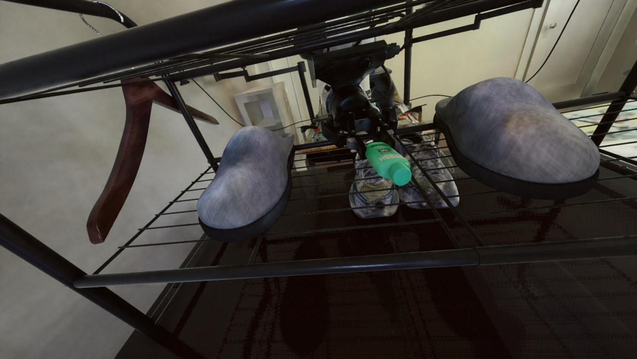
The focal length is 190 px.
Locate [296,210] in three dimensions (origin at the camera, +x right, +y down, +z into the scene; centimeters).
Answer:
(-5.3, 7.4, 46.9)

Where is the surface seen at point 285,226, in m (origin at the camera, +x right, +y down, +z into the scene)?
(-0.074, 0.104, 0.430)

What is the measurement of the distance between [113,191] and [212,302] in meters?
0.217

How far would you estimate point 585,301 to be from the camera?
22.7 centimetres

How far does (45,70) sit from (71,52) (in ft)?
0.063

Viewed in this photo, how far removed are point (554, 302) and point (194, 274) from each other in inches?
15.98

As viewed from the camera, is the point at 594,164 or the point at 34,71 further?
the point at 594,164

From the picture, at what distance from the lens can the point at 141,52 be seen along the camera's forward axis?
0.277ft

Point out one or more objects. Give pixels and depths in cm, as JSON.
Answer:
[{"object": "black metal shoe rack", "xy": [102, 55], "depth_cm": 8.5}, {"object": "brown wooden hanger", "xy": [144, 95], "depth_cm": 30.3}, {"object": "grey slipper", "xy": [263, 183], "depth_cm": 21.4}]

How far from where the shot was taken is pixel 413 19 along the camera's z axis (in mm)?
227

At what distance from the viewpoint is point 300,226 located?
1.382 ft

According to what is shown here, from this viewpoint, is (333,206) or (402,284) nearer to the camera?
(402,284)

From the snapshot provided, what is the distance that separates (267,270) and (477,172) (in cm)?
24.2

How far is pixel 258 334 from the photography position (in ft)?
0.861

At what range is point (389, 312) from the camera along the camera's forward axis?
255 mm

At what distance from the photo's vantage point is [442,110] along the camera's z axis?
1.007ft

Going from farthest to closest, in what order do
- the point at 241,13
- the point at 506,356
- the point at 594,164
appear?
the point at 506,356 > the point at 594,164 > the point at 241,13

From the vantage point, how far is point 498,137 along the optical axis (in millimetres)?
195
